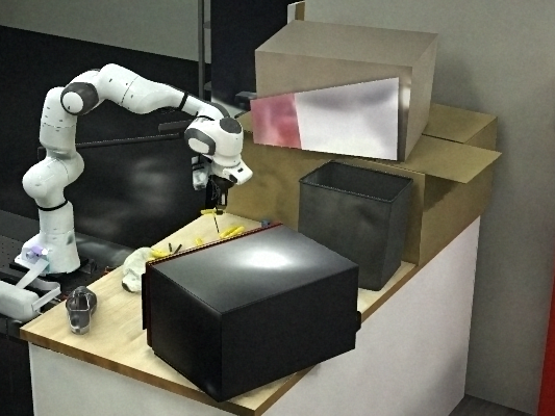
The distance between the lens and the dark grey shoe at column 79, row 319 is 11.4 feet.
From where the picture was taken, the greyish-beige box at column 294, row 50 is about 12.8 feet away.
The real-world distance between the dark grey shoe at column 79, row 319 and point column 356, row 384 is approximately 2.9 feet.
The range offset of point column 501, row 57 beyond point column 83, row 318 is 2.5 feet.
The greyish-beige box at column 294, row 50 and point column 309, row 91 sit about 0.5 feet from each other.
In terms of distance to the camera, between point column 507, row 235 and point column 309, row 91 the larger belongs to point column 507, row 235.
